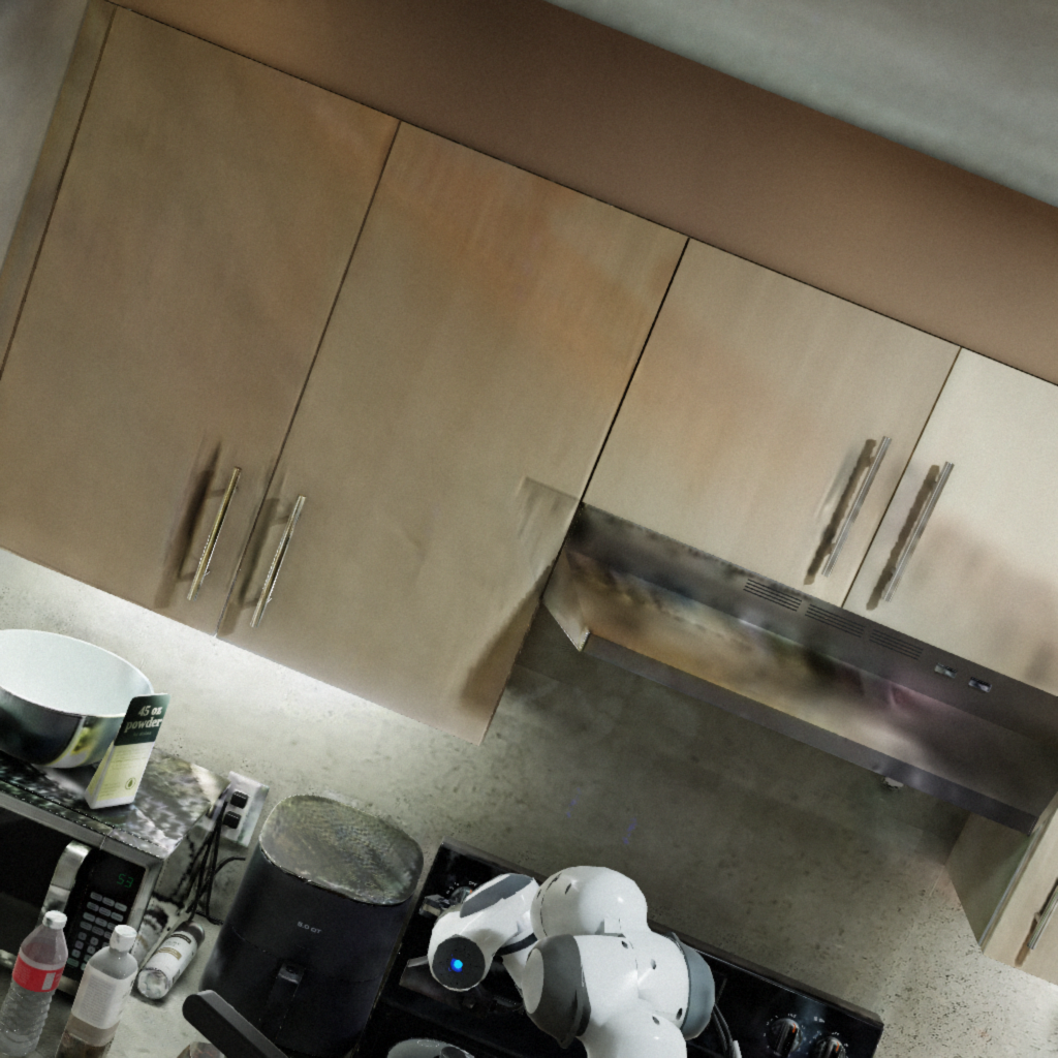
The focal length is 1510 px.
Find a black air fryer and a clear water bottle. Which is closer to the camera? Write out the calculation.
Black air fryer: at (291, 921), depth ≈ 223.8 cm
Clear water bottle: at (43, 964), depth ≈ 201.9 cm
Depths: 201.9 < 223.8
Answer: clear water bottle
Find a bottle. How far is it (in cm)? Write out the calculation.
Pixel: (98, 979)
Edge pixels: (75, 999), (121, 1015)
Size in the image = √((121 − 75)² + (1015 − 999)²) = 49 px
Actual size ≈ 6.8 cm
Depth = focal length × actual size / size in the image = 1510 × 6.8 / 49 = 209.6 cm
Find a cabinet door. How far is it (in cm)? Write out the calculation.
Pixel: (449, 493)
Edge pixels: (338, 688), (545, 178)
Size in the image = √((545 − 338)² + (688 − 178)²) = 550 px
Actual size ≈ 76.4 cm
Depth = focal length × actual size / size in the image = 1510 × 76.4 / 550 = 209.8 cm
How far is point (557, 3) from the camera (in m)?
1.93
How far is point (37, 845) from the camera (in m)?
2.15
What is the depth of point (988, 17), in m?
1.01
